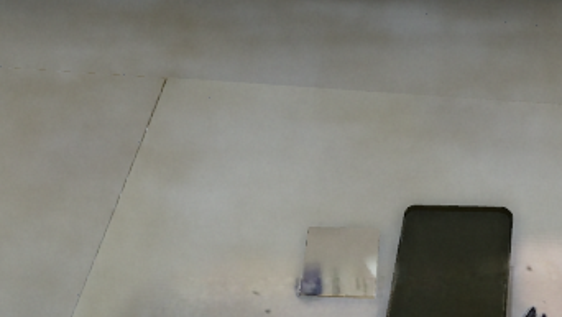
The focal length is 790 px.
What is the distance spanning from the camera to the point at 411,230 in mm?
559

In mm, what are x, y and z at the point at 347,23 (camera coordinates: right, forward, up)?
(61, 722, 121)

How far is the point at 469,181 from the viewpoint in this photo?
23.13 inches

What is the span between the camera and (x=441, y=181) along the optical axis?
590 mm

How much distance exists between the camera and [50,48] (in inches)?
29.01

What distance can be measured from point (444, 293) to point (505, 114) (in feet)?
0.594

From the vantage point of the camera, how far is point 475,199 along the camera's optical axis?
57.6cm

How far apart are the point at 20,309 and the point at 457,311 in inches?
11.70

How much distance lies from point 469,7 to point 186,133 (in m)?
0.283

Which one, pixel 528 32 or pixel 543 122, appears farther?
pixel 528 32

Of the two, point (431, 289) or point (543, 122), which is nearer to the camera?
point (431, 289)

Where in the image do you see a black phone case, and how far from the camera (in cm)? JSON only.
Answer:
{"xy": [431, 284], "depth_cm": 52.6}

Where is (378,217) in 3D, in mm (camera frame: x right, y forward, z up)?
(71, 574, -43)

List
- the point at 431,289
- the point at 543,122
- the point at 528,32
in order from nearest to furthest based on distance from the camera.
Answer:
the point at 431,289
the point at 543,122
the point at 528,32

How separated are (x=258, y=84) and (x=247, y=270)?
18.8 cm

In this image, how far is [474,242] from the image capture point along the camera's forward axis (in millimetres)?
547

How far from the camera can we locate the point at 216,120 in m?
0.656

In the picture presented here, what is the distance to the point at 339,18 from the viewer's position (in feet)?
2.389
